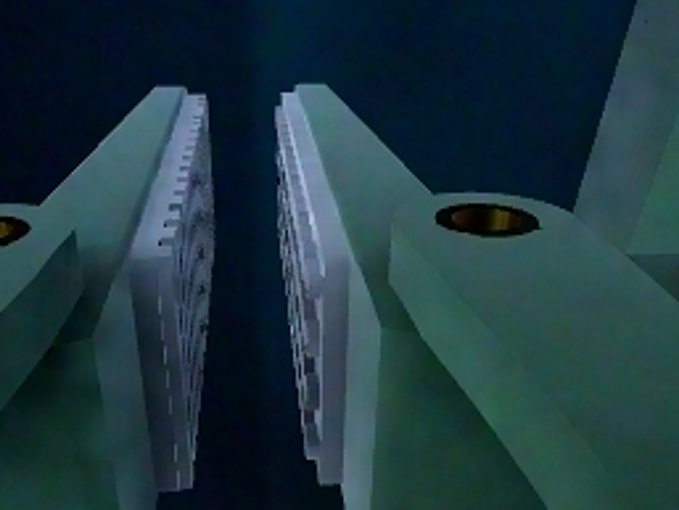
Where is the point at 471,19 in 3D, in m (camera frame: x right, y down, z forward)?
(0.153, -0.270, 0.976)

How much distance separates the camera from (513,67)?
998 millimetres

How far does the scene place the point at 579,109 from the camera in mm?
1013

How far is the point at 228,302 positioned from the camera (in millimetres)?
1243

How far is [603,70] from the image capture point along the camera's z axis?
3.235 ft

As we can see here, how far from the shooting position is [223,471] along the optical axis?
4.813 ft

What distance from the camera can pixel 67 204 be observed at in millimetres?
63

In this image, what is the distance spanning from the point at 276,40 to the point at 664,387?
103.0 cm

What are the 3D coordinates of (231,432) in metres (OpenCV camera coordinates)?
(-0.211, 0.345, 1.403)

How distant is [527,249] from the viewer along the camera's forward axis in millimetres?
41

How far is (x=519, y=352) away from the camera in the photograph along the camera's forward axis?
0.100 feet

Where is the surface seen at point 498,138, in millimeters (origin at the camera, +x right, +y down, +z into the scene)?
(204, -142, 1045)

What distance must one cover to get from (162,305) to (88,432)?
0.015 meters

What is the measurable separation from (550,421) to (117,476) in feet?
0.096

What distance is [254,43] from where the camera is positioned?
1.023 m
